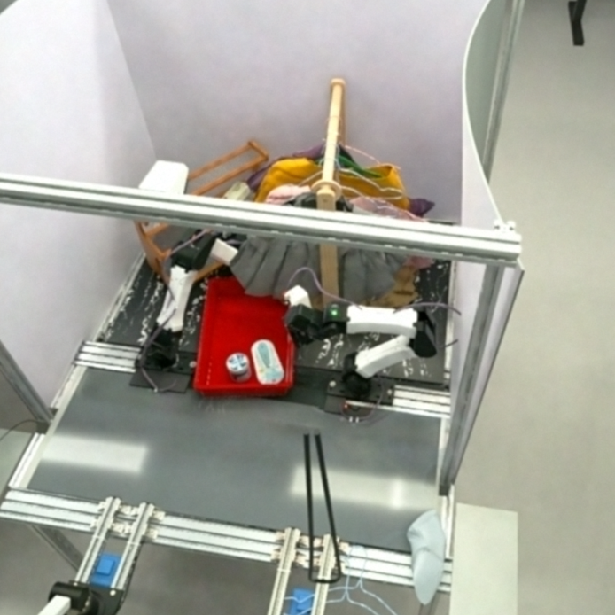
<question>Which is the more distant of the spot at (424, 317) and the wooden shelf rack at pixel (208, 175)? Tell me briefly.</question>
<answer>The wooden shelf rack at pixel (208, 175), it's more distant.</answer>
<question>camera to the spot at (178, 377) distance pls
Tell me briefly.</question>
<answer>The spot at (178, 377) sits about 2.10 meters away.</answer>
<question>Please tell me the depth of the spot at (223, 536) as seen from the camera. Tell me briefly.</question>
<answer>1.81 meters, roughly.</answer>
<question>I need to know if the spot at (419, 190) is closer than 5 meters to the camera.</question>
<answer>yes</answer>
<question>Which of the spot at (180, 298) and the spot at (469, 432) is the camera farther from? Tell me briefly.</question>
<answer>Probably the spot at (180, 298).</answer>
